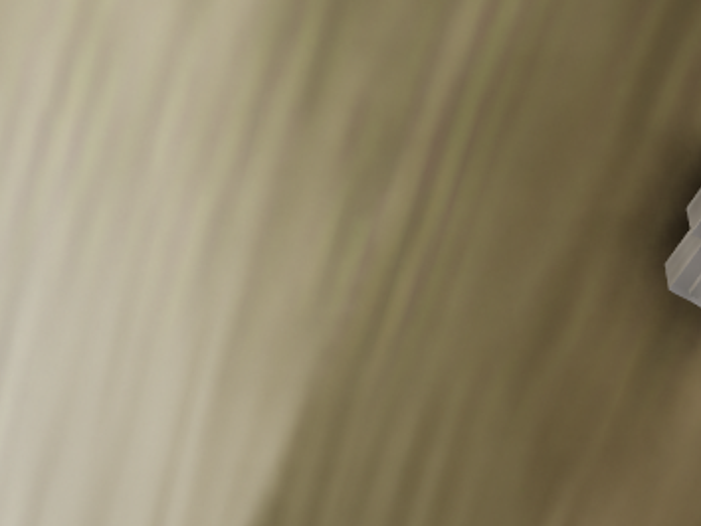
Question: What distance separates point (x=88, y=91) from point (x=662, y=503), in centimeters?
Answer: 5.4 cm

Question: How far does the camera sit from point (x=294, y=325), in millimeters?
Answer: 130 mm

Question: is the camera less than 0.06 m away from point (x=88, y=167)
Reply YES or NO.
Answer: NO

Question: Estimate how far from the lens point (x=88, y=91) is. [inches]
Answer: 4.8 in

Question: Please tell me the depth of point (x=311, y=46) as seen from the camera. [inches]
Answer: 4.7 in

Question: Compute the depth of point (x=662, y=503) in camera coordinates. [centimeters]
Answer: 13.5 cm

